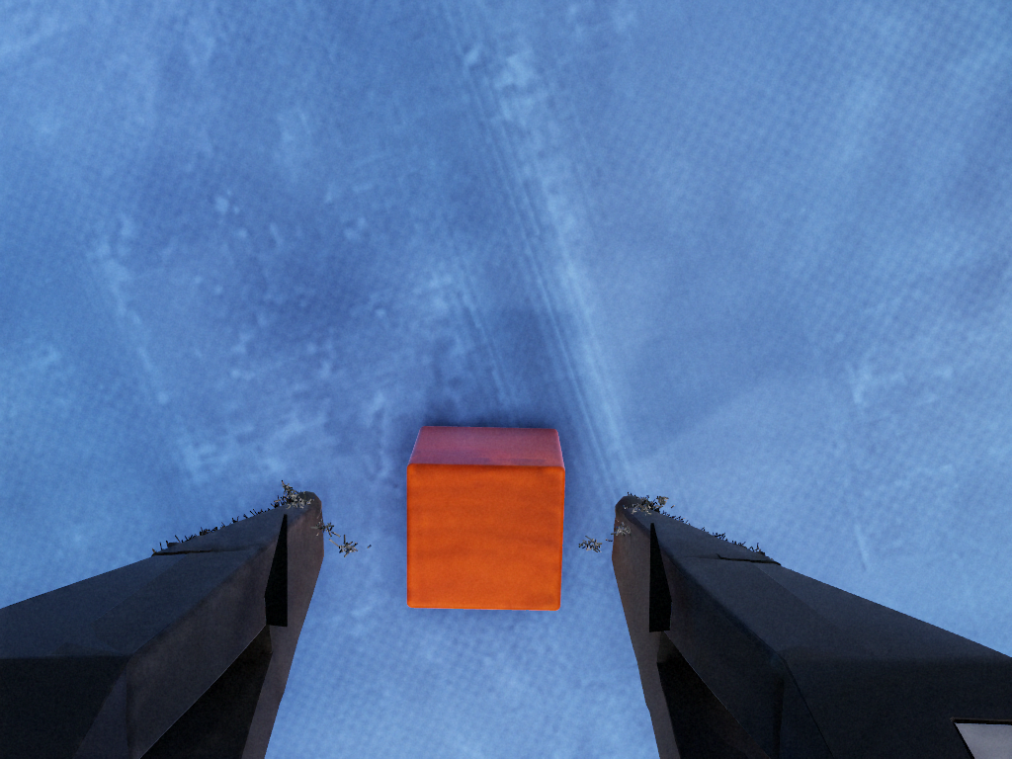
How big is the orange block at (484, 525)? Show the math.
Physical span: about 3.3 cm
Endpoints: (483, 609), (487, 427)
Span in pixels = sqrt((487 - 483)^2 + (609 - 427)^2) = 182 px
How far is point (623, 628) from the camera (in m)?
0.19
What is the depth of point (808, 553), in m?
0.18
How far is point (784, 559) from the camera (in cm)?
18.5
